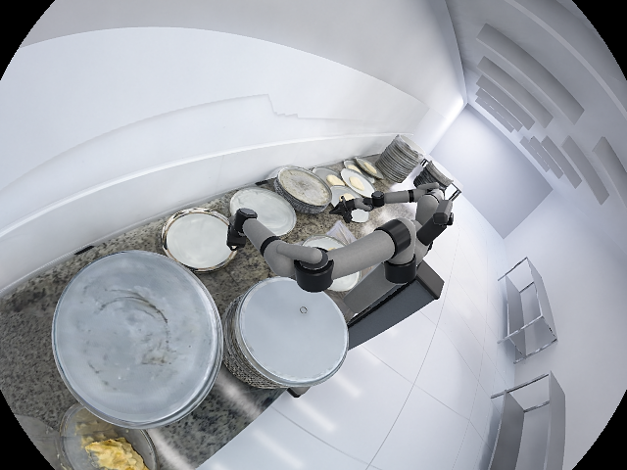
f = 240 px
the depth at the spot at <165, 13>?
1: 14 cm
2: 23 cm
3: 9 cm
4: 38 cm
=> 4
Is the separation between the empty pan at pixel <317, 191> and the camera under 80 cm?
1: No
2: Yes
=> 1
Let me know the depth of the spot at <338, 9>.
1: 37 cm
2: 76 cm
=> 2
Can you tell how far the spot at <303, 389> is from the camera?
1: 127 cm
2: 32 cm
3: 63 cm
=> 1
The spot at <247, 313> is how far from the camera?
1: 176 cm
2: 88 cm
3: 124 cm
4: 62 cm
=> 4
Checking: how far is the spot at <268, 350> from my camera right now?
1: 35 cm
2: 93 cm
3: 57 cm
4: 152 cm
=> 3
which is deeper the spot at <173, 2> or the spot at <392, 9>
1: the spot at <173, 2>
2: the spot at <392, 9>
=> 2
